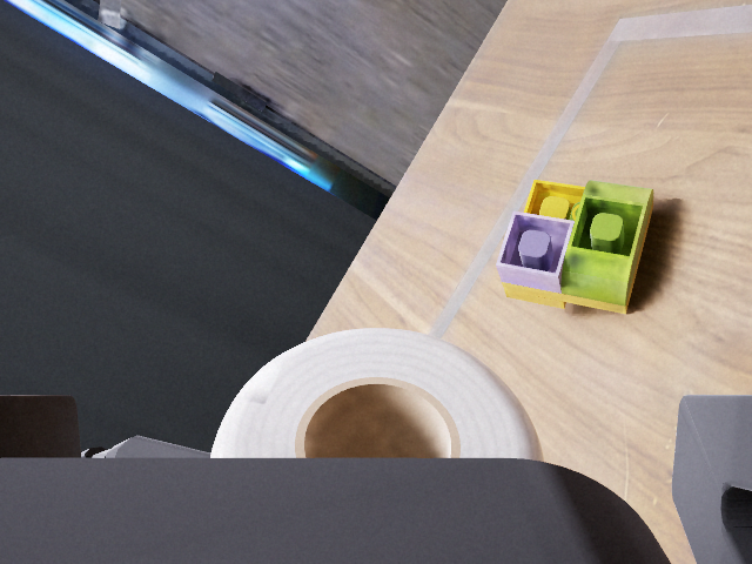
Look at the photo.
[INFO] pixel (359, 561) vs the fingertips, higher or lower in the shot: Lower.
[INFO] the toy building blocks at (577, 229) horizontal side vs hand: Right.
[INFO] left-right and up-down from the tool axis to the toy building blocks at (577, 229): 10.1 centimetres to the right, 2.6 centimetres down.
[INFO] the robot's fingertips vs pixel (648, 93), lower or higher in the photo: Lower.
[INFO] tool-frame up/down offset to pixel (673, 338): 6.9 centimetres down.
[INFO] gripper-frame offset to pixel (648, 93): 16.1 centimetres to the right, 3.9 centimetres up, 40.3 centimetres forward.
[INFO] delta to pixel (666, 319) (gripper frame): 13.6 centimetres to the right, 6.3 centimetres down, 27.4 centimetres forward.
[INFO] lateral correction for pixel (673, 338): Right.
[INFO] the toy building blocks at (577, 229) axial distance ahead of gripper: 30.8 centimetres.
